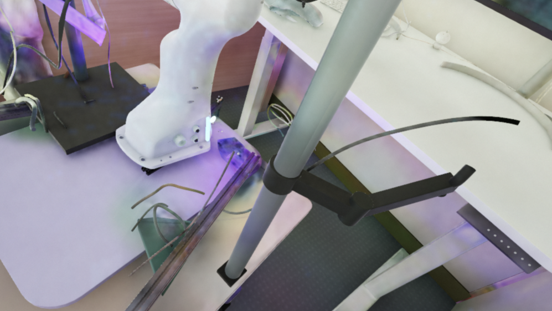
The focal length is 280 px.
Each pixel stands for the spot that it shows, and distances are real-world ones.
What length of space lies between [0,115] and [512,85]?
1585mm

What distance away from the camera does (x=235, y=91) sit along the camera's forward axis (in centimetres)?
219.5

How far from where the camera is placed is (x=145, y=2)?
3.589ft

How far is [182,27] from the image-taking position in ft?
1.507

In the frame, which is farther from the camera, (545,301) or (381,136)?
(545,301)

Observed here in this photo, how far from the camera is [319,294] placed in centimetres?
132.4

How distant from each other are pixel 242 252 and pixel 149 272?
186mm

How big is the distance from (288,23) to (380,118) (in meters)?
0.464

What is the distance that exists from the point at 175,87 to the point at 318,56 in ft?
1.485

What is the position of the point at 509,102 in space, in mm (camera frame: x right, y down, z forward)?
(754, -170, 1008)

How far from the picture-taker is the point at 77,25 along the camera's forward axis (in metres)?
0.546

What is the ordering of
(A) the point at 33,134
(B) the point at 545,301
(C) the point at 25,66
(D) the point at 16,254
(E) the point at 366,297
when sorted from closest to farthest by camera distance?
(D) the point at 16,254 < (A) the point at 33,134 < (C) the point at 25,66 < (B) the point at 545,301 < (E) the point at 366,297

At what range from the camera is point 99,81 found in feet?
2.342

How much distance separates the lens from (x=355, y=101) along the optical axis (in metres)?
0.753

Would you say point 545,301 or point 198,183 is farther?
point 545,301

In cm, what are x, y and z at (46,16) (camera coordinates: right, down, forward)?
(-48.7, -29.3, 56.3)

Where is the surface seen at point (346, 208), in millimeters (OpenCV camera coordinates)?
(75, 58, 315)

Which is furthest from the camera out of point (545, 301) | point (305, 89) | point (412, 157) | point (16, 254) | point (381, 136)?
point (305, 89)

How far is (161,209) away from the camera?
0.557m

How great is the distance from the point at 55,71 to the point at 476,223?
4.687ft

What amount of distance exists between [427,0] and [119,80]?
124.3cm

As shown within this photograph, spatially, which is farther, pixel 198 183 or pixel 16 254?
pixel 198 183

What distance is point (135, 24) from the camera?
112.7cm
